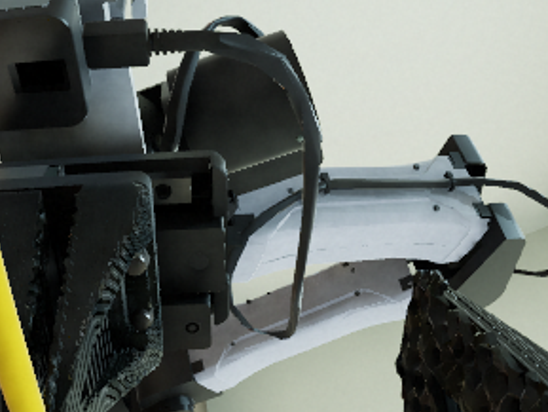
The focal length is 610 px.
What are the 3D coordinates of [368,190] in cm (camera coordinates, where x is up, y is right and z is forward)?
(0.9, 5.9, 37.7)

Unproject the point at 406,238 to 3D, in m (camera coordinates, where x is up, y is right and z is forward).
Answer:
(-0.020, 0.087, 0.393)

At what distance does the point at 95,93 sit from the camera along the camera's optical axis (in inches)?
7.69

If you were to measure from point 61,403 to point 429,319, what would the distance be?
0.086 m

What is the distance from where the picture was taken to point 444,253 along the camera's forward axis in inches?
16.34

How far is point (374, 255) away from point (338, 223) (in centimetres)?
5.6

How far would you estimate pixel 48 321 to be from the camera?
0.596 ft

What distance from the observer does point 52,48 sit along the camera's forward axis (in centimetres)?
15.0

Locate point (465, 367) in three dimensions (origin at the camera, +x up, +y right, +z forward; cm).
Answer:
(-2.3, 2.8, 8.4)

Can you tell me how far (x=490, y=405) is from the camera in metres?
0.080

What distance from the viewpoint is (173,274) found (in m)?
0.206

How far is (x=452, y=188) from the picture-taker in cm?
39.6

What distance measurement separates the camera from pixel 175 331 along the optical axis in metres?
0.209

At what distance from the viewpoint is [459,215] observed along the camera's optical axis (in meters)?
0.391

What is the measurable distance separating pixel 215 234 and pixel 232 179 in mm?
104
